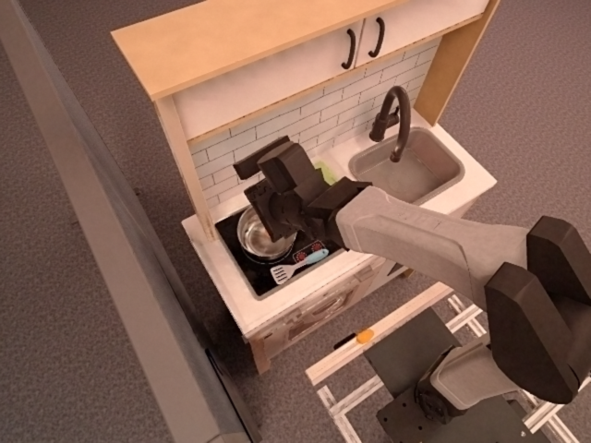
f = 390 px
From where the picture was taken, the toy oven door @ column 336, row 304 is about 0.888 meters away.
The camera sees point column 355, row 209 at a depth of 0.422 meters.
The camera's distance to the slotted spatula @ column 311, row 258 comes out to 0.764 meters.
